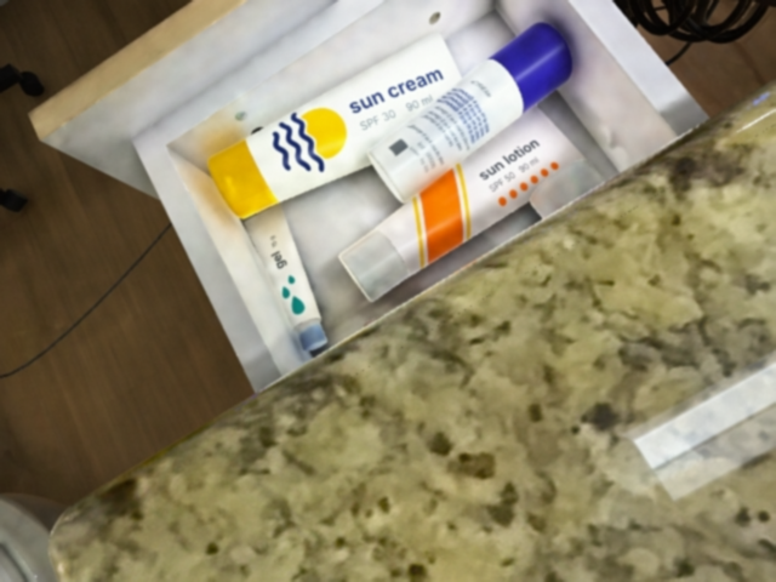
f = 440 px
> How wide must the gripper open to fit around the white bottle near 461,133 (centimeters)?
3.5 centimeters
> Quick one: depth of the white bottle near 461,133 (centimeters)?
23.5 centimeters
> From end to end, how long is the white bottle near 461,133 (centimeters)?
8.6 centimeters
